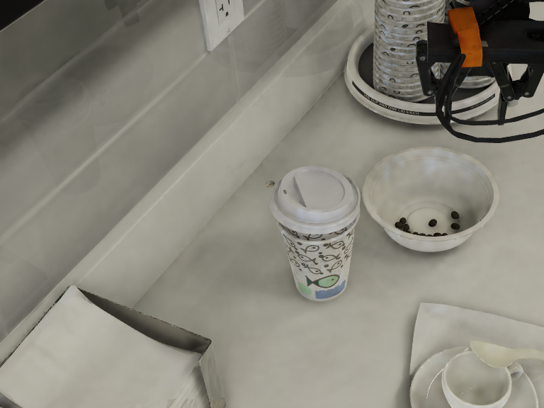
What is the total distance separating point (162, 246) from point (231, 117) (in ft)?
0.58

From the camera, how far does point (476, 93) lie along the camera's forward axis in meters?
1.14

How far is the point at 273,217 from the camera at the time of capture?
3.374 feet

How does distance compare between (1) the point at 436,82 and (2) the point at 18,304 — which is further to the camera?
(1) the point at 436,82

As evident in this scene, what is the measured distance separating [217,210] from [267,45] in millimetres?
214

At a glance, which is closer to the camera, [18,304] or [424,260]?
[18,304]

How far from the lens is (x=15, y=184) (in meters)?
0.74

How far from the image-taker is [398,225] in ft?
3.26

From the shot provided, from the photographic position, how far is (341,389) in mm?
849

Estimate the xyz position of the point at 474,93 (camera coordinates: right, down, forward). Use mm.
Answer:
(273, -149, 1135)

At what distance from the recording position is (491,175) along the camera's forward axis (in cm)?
97.1

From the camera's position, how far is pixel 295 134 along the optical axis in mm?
1136

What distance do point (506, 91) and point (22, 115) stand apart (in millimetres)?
514

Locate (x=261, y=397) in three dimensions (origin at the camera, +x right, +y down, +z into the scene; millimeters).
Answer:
(-10, 196, 850)

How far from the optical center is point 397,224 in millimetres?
994

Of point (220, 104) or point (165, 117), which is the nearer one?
point (165, 117)

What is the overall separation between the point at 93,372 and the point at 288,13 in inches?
20.69

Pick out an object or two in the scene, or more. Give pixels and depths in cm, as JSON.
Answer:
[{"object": "cream spoon", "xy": [500, 358], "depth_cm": 79.4}, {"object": "white bowl", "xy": [423, 197], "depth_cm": 102.7}, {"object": "white cup lid", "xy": [324, 196], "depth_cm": 84.4}, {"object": "paper cup", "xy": [318, 268], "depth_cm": 88.0}]
